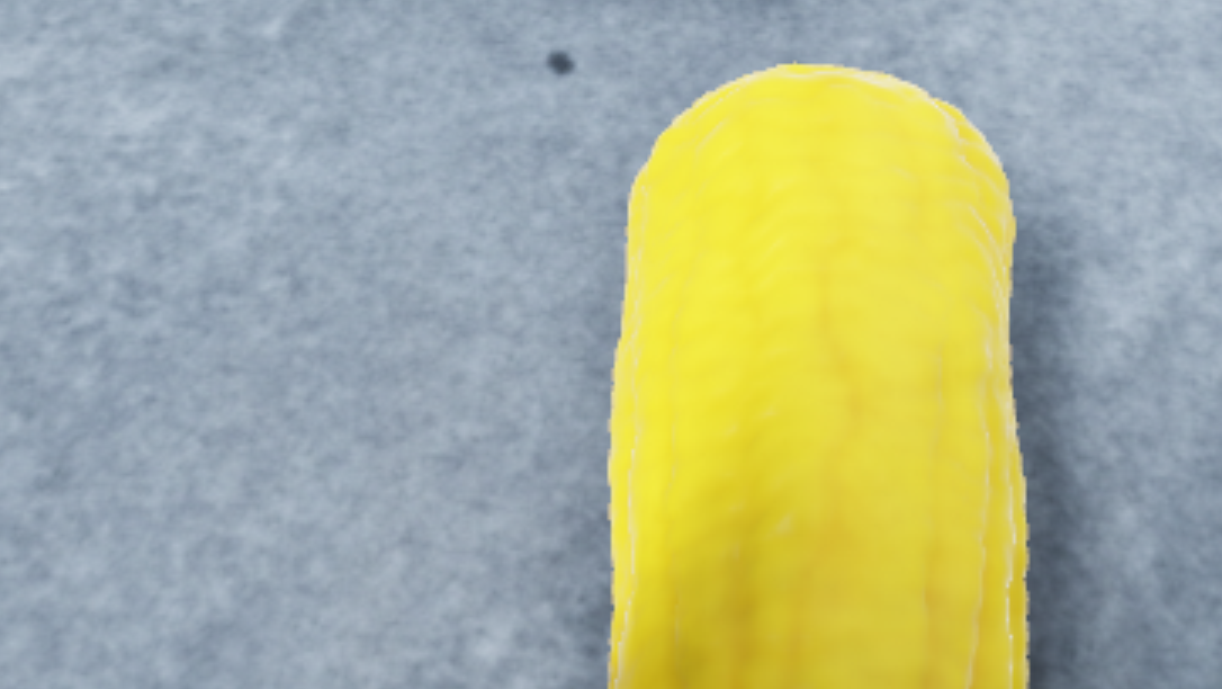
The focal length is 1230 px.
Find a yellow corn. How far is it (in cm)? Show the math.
Location: (801, 383)
Edge pixels: (611, 645), (1025, 645)
Apparent size = 1025 - 611 = 414 px
Actual size ≈ 3.7 cm
Distance = focal length * actual size / apparent size = 1230 * 3.7 / 414 = 11.0 cm
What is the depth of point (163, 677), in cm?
13.6
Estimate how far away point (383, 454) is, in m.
0.148
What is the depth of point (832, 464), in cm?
10.3
